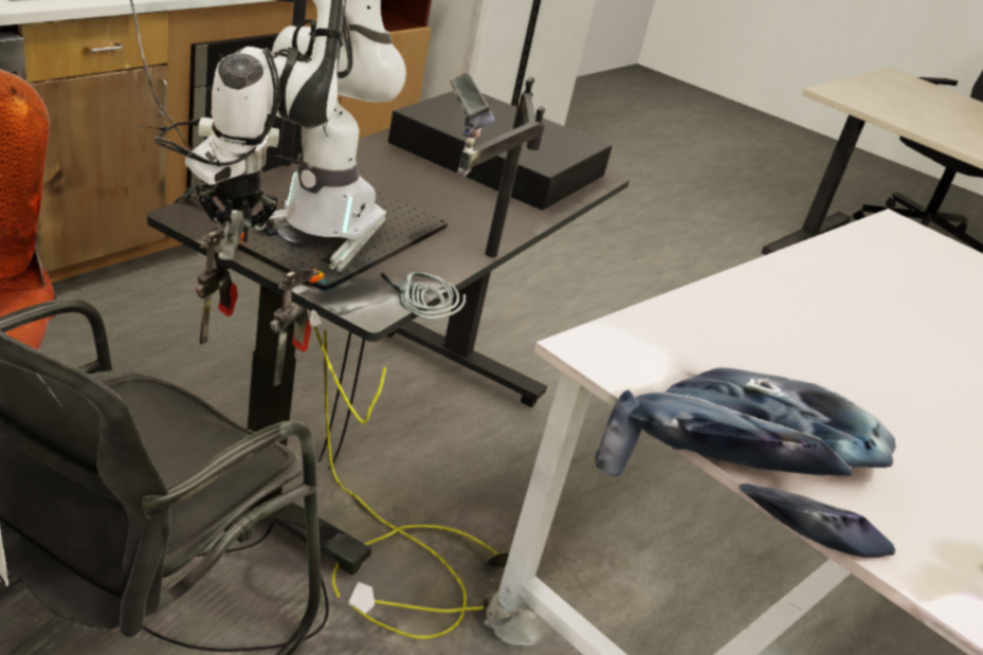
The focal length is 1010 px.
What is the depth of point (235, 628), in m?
2.212
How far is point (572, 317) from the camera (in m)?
3.649
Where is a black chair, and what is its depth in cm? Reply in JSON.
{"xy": [109, 442], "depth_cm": 141.4}
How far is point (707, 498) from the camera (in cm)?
292.3
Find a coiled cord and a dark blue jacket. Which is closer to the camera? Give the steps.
Coiled cord: pixel (405, 295), depth ≈ 199.8 cm
Dark blue jacket: pixel (764, 422), depth ≈ 163.7 cm
Comparison: 163.7 < 199.8
Closer: dark blue jacket
